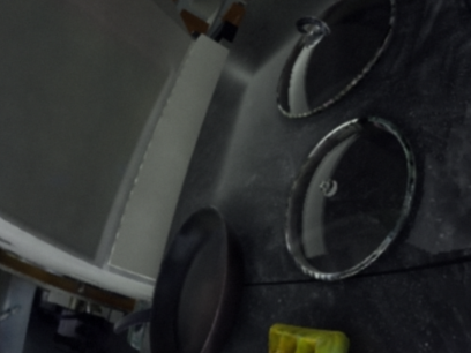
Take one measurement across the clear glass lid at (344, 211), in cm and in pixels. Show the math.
Real size ≈ 16.1 cm
Edges: (312, 277), (390, 121)
Size in the image = √((390 − 312)² + (277 − 121)²) = 174 px
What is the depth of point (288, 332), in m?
0.25
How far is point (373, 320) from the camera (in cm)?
23.1
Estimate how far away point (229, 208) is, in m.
0.53
